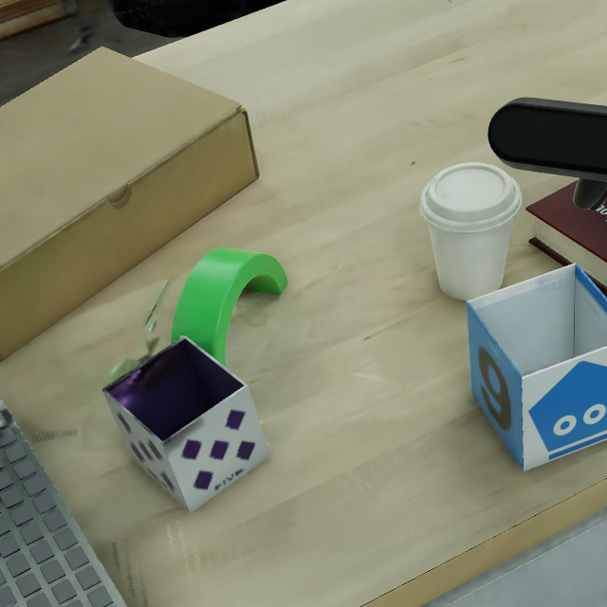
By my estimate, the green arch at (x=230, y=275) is 39.6 inches from the camera.
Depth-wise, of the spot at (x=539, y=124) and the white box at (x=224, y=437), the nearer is the spot at (x=539, y=124).
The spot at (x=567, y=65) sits 51.5 inches from the camera.
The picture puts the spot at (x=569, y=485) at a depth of 34.8 inches.
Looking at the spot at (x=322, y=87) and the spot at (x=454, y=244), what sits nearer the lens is the spot at (x=454, y=244).
